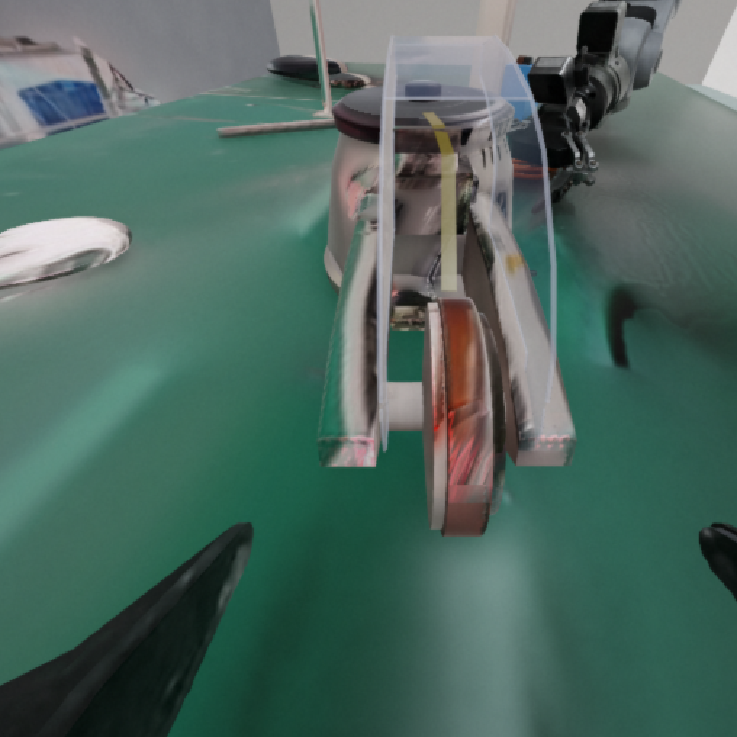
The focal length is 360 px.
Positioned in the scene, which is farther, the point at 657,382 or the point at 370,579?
the point at 657,382

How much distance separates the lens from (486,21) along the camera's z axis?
1.513ft

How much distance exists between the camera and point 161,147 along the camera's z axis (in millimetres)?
580

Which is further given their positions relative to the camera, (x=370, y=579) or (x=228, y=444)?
(x=228, y=444)

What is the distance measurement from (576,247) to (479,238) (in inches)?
8.76

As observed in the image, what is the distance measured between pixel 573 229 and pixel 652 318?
140 mm

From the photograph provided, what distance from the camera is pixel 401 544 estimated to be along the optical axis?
0.183 m

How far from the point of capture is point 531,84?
0.306m

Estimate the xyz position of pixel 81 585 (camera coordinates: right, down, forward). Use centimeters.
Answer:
(-11.5, 8.1, 19.2)

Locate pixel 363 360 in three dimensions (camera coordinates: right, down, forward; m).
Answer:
(0.000, -0.007, 0.129)

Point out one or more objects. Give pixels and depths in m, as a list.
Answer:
- clear plastic cover (537, 280): 0.102 m
- white glove (32, 251): 0.335 m
- narrow wheel (467, 449): 0.102 m

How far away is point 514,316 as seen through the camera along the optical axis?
12.9 centimetres

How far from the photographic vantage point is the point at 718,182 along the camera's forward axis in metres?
0.383

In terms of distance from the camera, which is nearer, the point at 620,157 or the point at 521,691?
the point at 521,691

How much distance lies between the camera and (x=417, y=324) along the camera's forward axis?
0.207m

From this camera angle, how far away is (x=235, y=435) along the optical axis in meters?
0.227

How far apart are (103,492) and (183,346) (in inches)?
3.89

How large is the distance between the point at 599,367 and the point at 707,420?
61mm
